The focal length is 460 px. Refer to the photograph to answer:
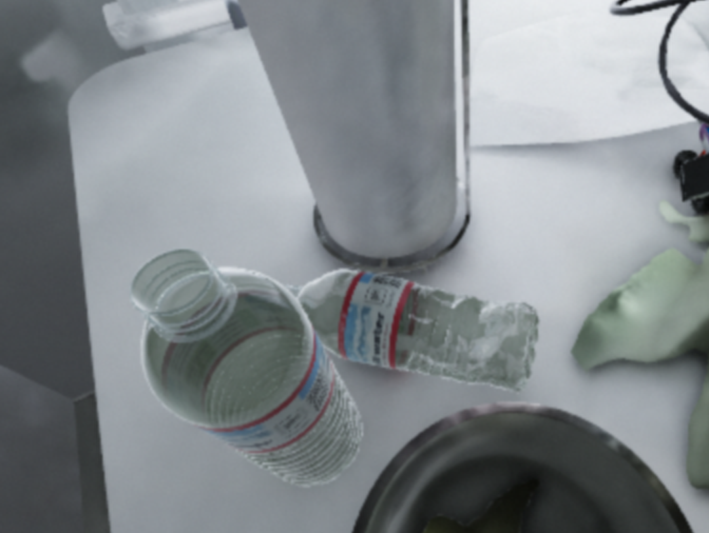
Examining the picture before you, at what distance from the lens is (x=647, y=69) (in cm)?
47.4

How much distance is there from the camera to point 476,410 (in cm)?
22.1

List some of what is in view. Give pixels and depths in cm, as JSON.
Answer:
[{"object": "clear plastic container", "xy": [472, 355], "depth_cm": 28.8}, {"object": "water bottle", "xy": [248, 330], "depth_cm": 17.0}, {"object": "paper towel holder", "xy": [466, 10], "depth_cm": 24.9}]

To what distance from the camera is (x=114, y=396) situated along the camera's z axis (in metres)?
0.363

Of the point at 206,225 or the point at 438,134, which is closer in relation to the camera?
the point at 438,134

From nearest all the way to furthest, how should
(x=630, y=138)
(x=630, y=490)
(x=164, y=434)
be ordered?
1. (x=630, y=490)
2. (x=164, y=434)
3. (x=630, y=138)

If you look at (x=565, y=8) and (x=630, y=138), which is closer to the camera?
(x=630, y=138)

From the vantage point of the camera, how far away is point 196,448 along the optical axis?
0.329 m

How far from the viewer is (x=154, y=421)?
1.135ft

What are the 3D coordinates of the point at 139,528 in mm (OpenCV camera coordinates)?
(-126, 159, 307)

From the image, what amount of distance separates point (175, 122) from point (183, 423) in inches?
13.38

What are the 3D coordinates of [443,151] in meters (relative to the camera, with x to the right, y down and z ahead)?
(0.063, -0.079, 0.309)

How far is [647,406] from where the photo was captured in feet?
0.915

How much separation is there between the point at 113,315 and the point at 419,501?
0.281m

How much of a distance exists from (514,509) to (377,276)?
165mm

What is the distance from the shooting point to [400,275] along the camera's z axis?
37.9 cm

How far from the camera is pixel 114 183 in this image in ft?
1.641

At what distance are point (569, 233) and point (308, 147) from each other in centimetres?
22.9
